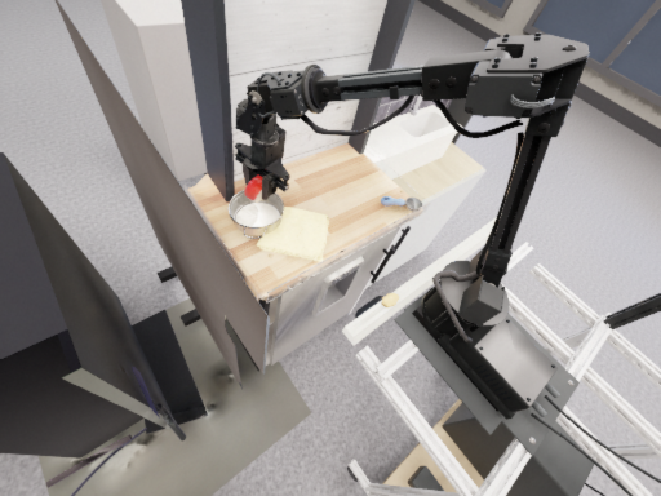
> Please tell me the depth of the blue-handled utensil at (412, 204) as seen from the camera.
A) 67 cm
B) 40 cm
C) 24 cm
A
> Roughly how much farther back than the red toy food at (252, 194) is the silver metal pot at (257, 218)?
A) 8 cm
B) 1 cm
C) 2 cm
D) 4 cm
A
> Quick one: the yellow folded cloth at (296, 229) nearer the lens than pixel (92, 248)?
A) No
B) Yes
B
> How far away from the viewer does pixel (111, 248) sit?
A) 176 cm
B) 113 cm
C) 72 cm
B
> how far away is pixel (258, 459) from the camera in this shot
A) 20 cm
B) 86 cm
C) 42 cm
B
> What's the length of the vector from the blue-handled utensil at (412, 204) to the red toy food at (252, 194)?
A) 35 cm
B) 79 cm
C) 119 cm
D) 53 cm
A
